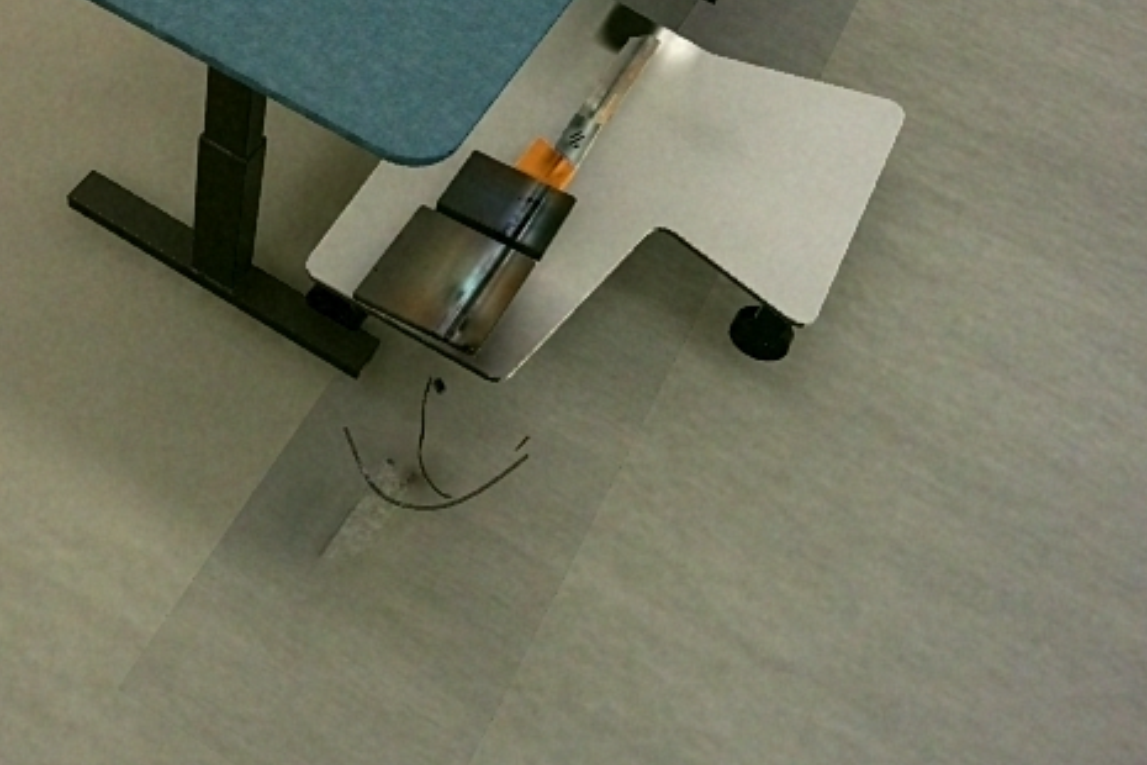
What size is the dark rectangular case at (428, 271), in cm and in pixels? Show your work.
Physical span ~ 19.9 cm
Edges: (384, 249), (505, 310)
Apparent span = sqrt((505 - 384)**2 + (310 - 249)**2) = 136 px
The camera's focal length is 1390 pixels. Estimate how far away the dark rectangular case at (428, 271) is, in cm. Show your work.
Distance from the camera = focal length * physical span / apparent span = 1390 * 19.9 / 136 = 203.4 cm
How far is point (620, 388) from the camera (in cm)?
222.2
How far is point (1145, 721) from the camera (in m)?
2.021
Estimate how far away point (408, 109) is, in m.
1.517
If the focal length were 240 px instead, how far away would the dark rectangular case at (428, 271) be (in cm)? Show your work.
Distance from the camera = focal length * physical span / apparent span = 240 * 19.9 / 136 = 35.1 cm
